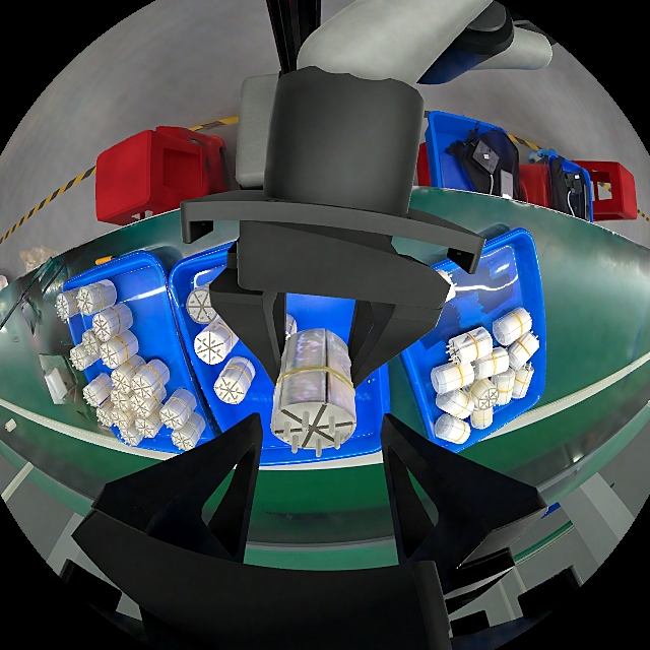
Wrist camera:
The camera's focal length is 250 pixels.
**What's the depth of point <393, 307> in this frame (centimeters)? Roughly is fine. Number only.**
8

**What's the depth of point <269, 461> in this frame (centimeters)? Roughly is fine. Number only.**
36

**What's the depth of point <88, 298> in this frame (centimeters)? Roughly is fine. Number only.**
23

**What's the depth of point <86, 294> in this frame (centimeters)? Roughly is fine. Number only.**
23

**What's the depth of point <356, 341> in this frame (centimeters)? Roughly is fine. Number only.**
14

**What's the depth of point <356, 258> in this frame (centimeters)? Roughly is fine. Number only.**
7

